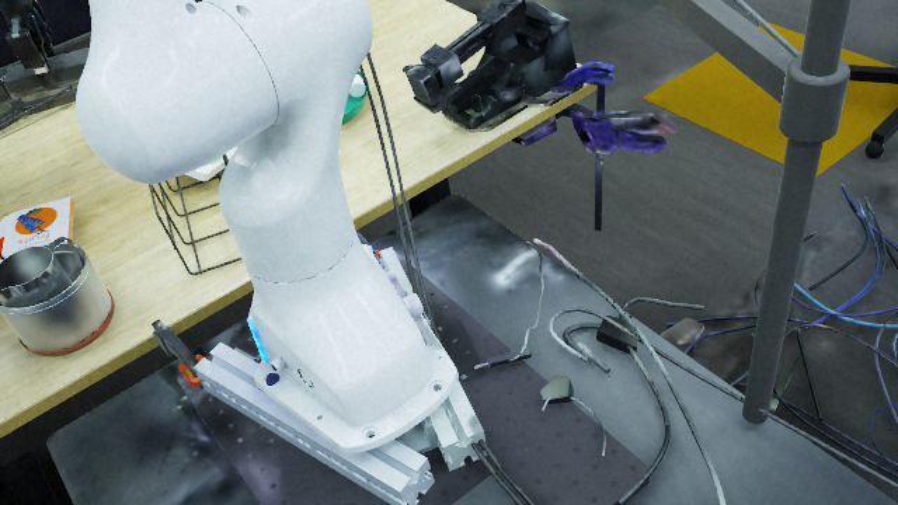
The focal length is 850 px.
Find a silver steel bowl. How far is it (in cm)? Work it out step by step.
Pixel: (70, 319)
Endpoints: (20, 342), (100, 280)
Apparent size = √((100 − 20)² + (342 − 280)²) = 101 px
Actual size ≈ 11.6 cm
Distance = focal length × actual size / apparent size = 850 × 11.6 / 101 = 97.6 cm
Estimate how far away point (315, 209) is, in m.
0.732
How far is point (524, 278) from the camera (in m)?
1.033
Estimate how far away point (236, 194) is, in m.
0.730
